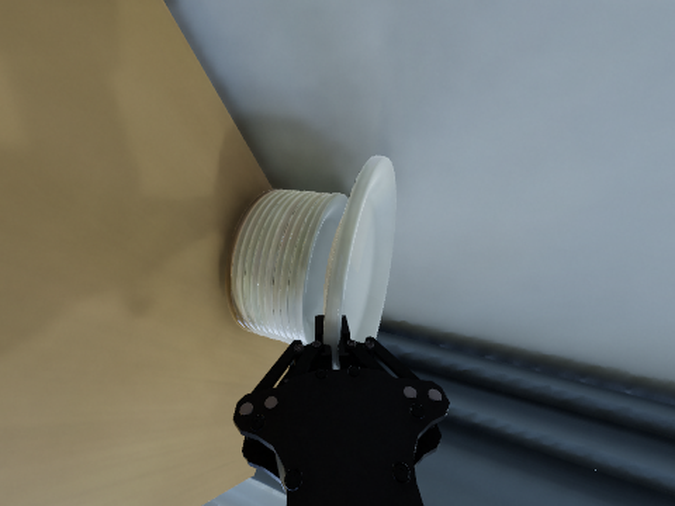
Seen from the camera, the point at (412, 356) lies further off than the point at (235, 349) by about 44.5 centimeters.
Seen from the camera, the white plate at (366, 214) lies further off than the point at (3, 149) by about 11.1 centimeters.
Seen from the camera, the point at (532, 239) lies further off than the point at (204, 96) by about 11.8 centimeters.
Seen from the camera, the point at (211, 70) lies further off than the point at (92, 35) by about 9.6 centimeters.
